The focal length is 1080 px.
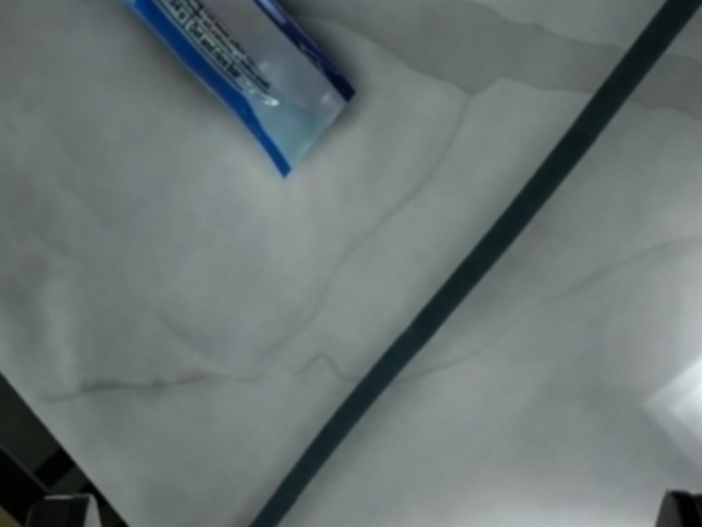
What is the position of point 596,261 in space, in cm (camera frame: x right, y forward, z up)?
(8.5, 37.7, 0.1)

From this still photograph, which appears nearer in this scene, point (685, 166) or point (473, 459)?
point (685, 166)

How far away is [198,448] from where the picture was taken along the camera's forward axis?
1.383 ft

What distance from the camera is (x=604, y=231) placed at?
376 mm

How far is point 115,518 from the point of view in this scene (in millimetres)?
1467

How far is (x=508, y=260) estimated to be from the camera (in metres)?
0.384

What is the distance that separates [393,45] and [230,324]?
0.396 feet

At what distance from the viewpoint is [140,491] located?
430 millimetres

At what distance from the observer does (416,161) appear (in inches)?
15.27

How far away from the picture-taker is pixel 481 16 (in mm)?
376

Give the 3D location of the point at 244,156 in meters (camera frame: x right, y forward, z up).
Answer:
(-0.040, 0.403, 0.040)

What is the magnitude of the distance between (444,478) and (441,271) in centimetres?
7.7

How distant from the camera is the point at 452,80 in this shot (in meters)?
0.381

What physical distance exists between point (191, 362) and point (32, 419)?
1.133m

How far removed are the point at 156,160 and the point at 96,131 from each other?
0.027m

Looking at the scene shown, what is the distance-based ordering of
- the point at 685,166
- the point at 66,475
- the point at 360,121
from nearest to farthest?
1. the point at 685,166
2. the point at 360,121
3. the point at 66,475

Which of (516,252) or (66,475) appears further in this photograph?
(66,475)
